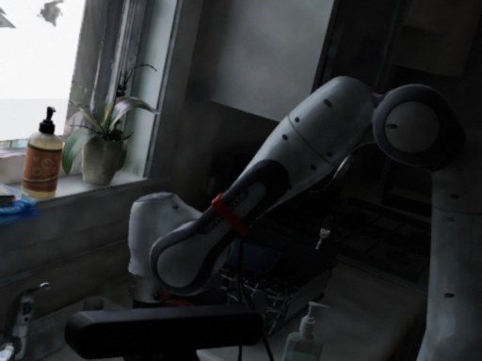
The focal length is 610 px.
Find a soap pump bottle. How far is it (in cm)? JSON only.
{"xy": [40, 159], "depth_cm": 116.8}
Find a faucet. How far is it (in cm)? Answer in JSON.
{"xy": [22, 309], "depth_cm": 106.2}
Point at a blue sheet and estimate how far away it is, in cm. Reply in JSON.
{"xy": [12, 213], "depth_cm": 110.0}
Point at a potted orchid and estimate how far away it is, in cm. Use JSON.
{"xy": [95, 164], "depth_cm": 132.3}
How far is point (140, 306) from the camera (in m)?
1.035
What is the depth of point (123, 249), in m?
1.513
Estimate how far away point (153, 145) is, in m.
1.475
